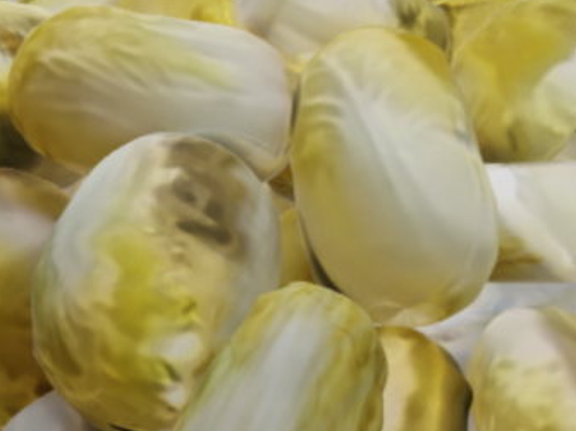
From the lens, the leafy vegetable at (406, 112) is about 461 mm away.
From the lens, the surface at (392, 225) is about 435 mm away.
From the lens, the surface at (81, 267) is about 381 mm away.
